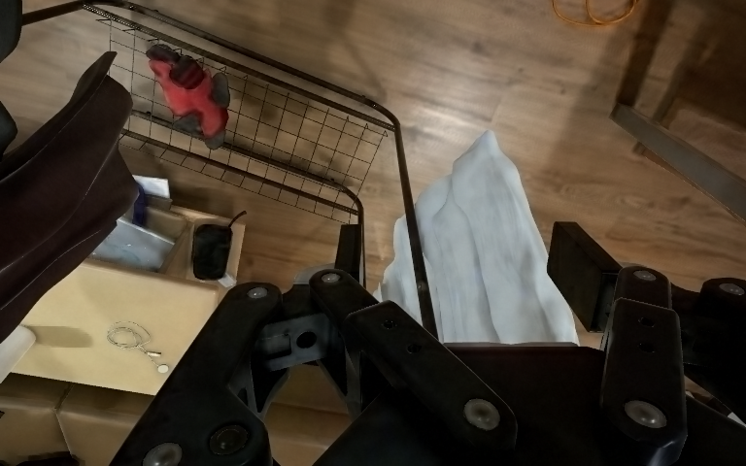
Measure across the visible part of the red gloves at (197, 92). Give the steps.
True size ~ 17.3 cm
Opposite edges: (168, 104), (228, 80)
Size in the image = sqrt((228 - 168)**2 + (104 - 80)**2) = 65 px
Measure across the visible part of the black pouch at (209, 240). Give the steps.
True size ~ 11.4 cm
Opposite edges: (195, 235), (231, 248)
Size in the image = sqrt((231 - 195)**2 + (248 - 235)**2) = 38 px
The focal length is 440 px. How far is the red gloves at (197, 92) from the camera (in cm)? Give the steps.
Distance = focal length * true size / size in the image = 440 * 17.3 / 65 = 117.1 cm
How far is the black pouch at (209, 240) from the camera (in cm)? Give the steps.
Distance = focal length * true size / size in the image = 440 * 11.4 / 38 = 132.0 cm
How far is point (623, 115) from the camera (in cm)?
130.5
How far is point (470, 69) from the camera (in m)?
1.28
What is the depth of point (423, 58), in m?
1.26
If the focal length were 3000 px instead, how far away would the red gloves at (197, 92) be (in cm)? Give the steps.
Distance = focal length * true size / size in the image = 3000 * 17.3 / 65 = 798.5 cm
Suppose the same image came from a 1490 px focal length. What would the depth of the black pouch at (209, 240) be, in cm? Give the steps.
Distance = focal length * true size / size in the image = 1490 * 11.4 / 38 = 447.0 cm
